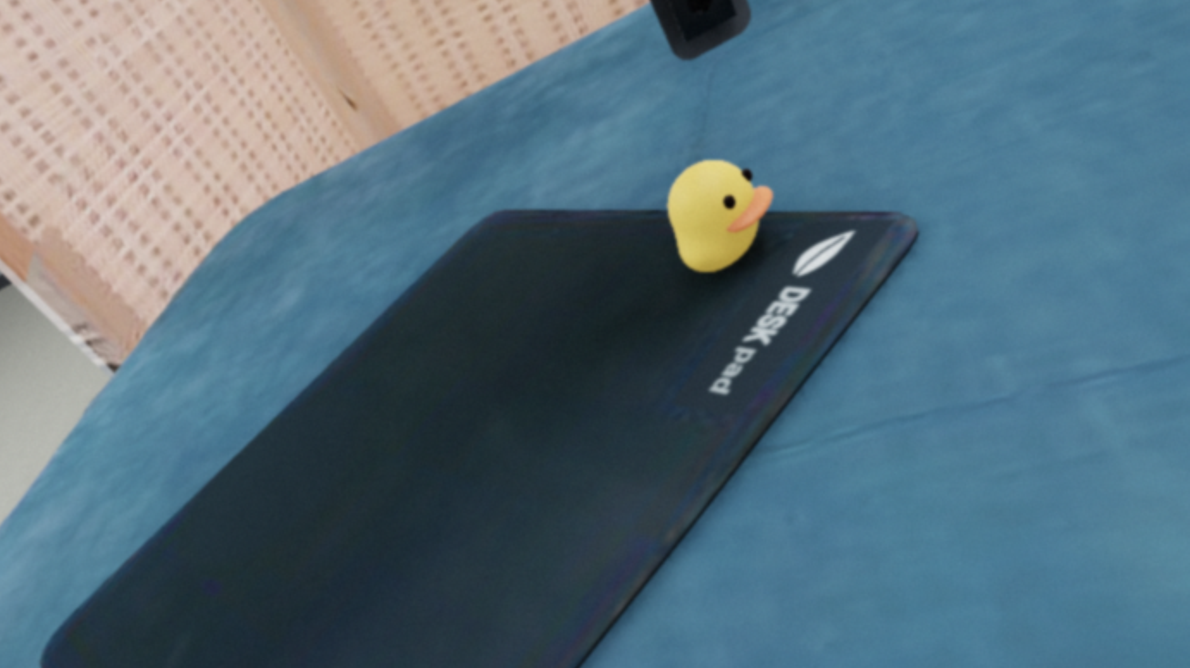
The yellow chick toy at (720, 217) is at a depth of 31 cm.
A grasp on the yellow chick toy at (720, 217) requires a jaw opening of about 3 cm.
